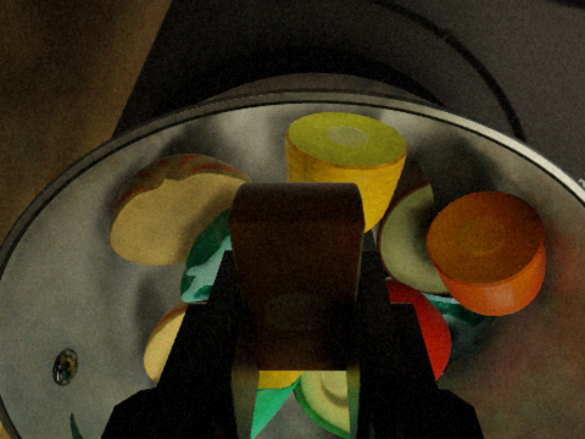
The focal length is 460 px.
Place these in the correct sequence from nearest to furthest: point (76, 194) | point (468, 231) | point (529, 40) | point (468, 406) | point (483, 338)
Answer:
1. point (468, 406)
2. point (76, 194)
3. point (468, 231)
4. point (529, 40)
5. point (483, 338)

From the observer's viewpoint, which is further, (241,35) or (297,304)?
(241,35)

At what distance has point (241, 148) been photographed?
7.14 inches

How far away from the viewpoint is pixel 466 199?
0.155m

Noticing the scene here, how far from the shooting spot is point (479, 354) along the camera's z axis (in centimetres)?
20.1

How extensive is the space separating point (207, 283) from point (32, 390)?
2.44 inches

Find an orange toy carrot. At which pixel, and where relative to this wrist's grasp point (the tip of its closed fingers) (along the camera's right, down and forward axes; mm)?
[488, 255], offset (58, -9, 25)

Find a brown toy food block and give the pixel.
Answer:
[283,307]

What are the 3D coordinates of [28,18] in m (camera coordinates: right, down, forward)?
(-0.132, -0.101, 0.240)

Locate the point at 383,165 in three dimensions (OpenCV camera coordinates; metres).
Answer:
(0.028, -0.017, 0.141)

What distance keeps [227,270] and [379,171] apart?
64mm

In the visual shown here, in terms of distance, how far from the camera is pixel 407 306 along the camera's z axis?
9.9 centimetres

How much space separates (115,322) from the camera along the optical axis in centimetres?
19.1

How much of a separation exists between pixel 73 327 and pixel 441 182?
0.147 metres

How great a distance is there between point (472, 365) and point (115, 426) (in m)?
0.174

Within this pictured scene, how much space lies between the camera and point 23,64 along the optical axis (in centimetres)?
25.1

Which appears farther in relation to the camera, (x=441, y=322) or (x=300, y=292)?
(x=441, y=322)

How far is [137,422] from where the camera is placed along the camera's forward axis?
7.0 centimetres

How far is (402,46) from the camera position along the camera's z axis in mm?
179
